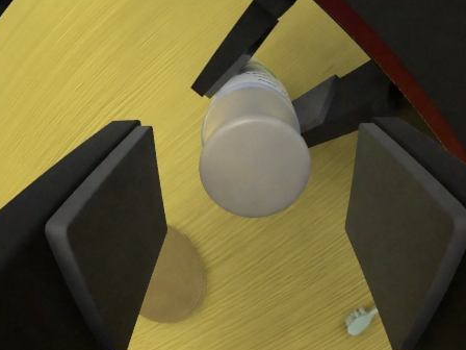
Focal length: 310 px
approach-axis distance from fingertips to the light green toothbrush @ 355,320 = 83 mm.
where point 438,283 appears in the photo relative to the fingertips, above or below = Below.
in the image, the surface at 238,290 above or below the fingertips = Below.
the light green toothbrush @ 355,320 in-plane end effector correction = 83 mm right, then 169 mm down.
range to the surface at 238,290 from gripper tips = 211 mm.
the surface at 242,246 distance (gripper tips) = 196 mm.
